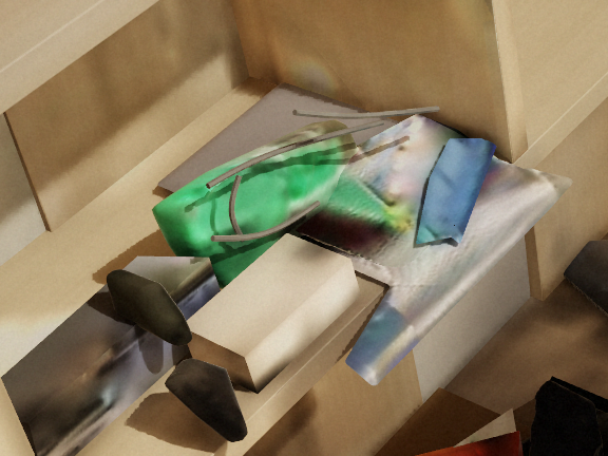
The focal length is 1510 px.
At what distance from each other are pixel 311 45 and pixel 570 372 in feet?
1.891

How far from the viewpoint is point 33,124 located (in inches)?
37.90

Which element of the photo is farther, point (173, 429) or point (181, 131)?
point (181, 131)

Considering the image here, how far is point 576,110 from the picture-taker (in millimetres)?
1011

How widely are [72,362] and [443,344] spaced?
687mm

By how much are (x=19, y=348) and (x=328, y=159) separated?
22.3 centimetres

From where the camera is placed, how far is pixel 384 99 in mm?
1017

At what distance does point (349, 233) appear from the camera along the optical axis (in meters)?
0.925

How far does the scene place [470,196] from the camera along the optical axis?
93.3cm

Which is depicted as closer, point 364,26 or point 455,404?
point 364,26

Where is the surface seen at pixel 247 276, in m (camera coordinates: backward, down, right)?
(-0.883, 0.028, -0.033)

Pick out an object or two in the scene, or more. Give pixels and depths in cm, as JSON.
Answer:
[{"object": "small carton", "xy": [259, 318], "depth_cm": 85.3}]

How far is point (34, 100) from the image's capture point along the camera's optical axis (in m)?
0.957

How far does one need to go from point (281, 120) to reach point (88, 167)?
13.5 centimetres

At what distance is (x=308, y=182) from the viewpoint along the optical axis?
0.929 meters

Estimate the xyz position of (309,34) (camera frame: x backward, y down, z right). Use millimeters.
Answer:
(-1029, -132, 4)

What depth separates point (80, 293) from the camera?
37.33 inches
